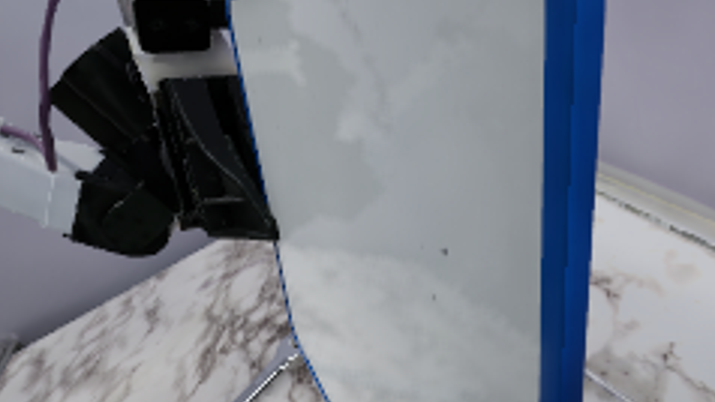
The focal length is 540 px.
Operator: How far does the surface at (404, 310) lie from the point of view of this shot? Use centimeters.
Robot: About 14.3 cm.
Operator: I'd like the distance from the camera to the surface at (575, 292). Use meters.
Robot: That's 0.069 m.
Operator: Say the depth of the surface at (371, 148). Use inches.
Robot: Around 5.7 in.
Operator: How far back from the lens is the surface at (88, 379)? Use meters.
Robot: Roughly 0.691 m.
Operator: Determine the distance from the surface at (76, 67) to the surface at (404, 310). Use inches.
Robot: 14.9 in or so.
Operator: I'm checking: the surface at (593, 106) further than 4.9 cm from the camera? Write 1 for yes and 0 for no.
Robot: 1
